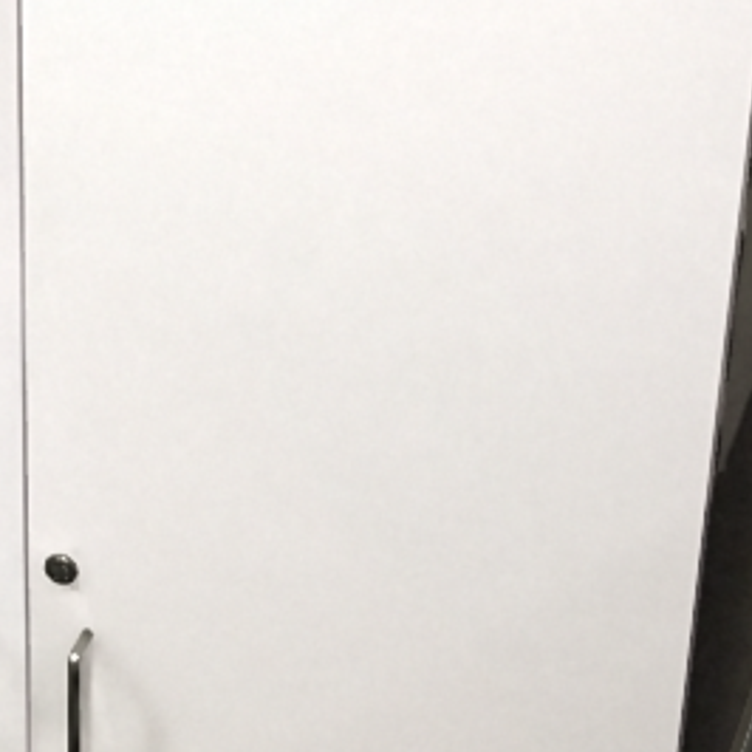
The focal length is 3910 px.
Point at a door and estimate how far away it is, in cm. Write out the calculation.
Position in the image: (323, 278)
Opposite edges: (28, 425), (720, 425)
Apparent span = 720 − 28 = 692 px
True span ≈ 41.4 cm
Distance from the camera = focal length × true span / apparent span = 3910 × 41.4 / 692 = 233.9 cm
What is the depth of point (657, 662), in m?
2.27
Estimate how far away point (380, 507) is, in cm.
228.0
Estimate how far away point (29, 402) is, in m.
2.33
